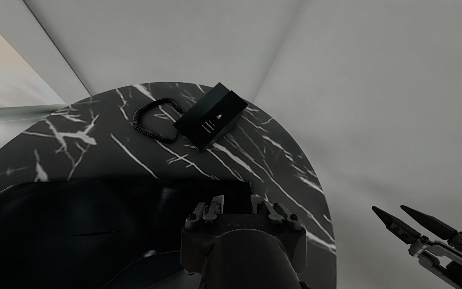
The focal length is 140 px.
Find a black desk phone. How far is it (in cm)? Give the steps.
Location: (201, 140)
Edges: (193, 145), (243, 99)
Apparent span = √((243 - 193)² + (145 - 99)²) = 68 px
True span ≈ 19.4 cm
Depth = focal length · true span / apparent span = 140 · 19.4 / 68 = 39.9 cm
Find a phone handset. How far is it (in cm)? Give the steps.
Location: (202, 109)
Edges: (178, 130), (224, 85)
Apparent span = √((224 - 178)² + (130 - 85)²) = 64 px
True span ≈ 18.9 cm
Depth = focal length · true span / apparent span = 140 · 18.9 / 64 = 41.3 cm
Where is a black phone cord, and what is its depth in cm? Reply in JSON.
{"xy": [166, 100], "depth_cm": 46.1}
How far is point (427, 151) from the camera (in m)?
0.384
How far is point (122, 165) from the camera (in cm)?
34.4
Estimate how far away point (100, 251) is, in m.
0.226
